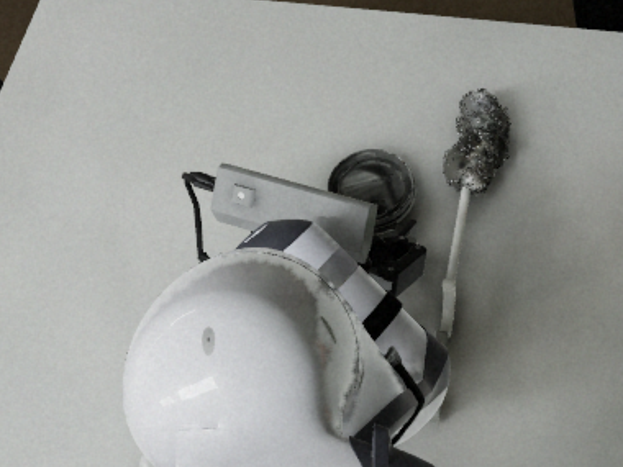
Can you tell how far pixel (336, 438) is from the camera?
a) 0.53 m
b) 0.94 m
c) 0.30 m
d) 1.66 m
a) 0.53 m
Can you tell how far pixel (56, 61) is from the camera?
a) 1.34 m
b) 0.84 m
a) 1.34 m
Can you tell how far pixel (33, 154) is from the camera?
a) 1.28 m
b) 4.51 m
c) 2.40 m
d) 0.68 m
a) 1.28 m
Can you tell how far pixel (51, 30) is from the camera?
a) 0.63 m
b) 0.43 m
c) 0.92 m
d) 1.36 m
d) 1.36 m
Can you tell how far pixel (333, 156) is from the camera?
a) 1.91 m
b) 1.22 m
b) 1.22 m
Can you tell how far pixel (602, 45) is from the camera?
a) 0.40 m
b) 1.24 m
c) 2.17 m
d) 0.71 m
b) 1.24 m
